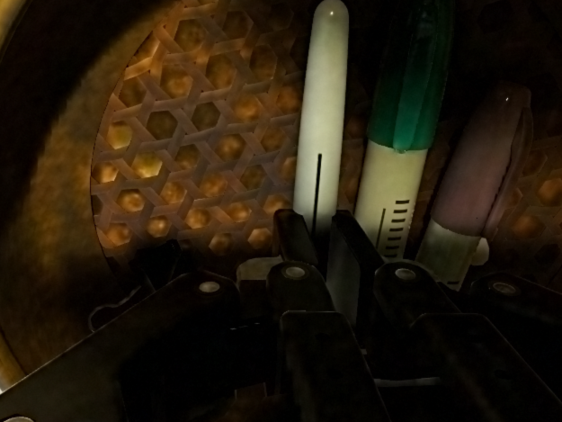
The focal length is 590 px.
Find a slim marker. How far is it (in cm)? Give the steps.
Position in the image: (331, 45)
Opposite edges: (298, 137), (342, 141)
Size in the image = √((342 − 298)² + (141 − 137)²) = 44 px
Physical size ≈ 1.1 cm
Distance = focal length × physical size / size in the image = 590 × 1.1 / 44 = 14.8 cm
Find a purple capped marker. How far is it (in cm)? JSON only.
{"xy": [467, 180], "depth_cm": 19.3}
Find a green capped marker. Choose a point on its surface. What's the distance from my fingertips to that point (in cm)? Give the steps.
Where the fingertips would meet: pixel (309, 238), depth ≈ 17.0 cm
Green capped marker: pixel (385, 177), depth ≈ 19.5 cm
Ahead = object depth − fingertip depth = 19.5 − 17.0 = 2.5 cm
Right of the fingertips ≈ 2.9 cm
Down from the fingertips ≈ -1.6 cm
Straight-line distance = √(ahead² + right² + down²) = √(2.5² + 2.9² + (-1.6)²) = 4.1 cm
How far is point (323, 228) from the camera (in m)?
0.16
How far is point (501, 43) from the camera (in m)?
0.20
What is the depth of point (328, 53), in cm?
14.5
